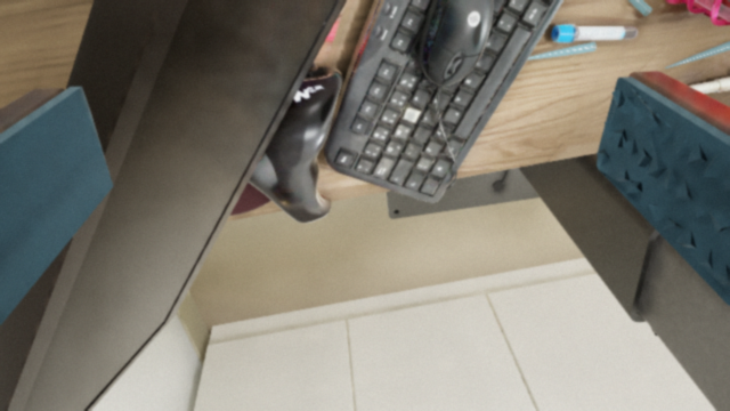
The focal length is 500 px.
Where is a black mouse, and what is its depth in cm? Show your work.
Position in the image: (463, 35)
Edge pixels: (423, 32), (484, 47)
Size in pixels = sqrt((484 - 423)^2 + (47 - 32)^2) = 63 px
Physical size ≈ 5.4 cm
Depth = focal length * physical size / size in pixels = 500 * 5.4 / 63 = 42.9 cm
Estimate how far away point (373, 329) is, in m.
1.538
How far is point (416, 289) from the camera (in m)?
1.679
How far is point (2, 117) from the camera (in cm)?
7.6
